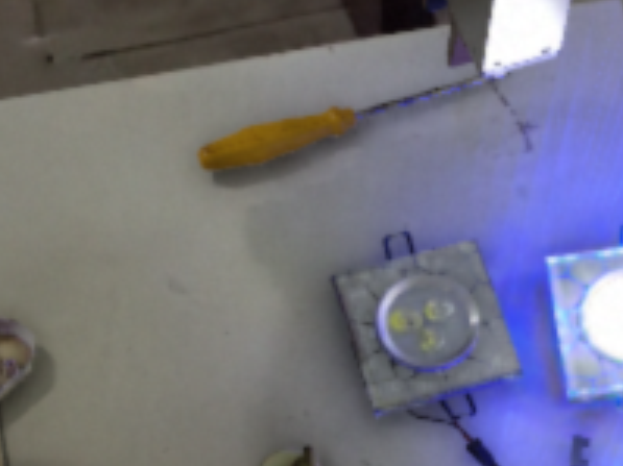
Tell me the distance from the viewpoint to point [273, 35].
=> ~2.89 meters.
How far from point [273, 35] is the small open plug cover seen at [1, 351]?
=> ~0.98 meters.
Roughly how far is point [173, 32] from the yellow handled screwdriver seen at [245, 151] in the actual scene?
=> ~0.93 meters.
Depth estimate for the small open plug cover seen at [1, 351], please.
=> ~1.94 meters.
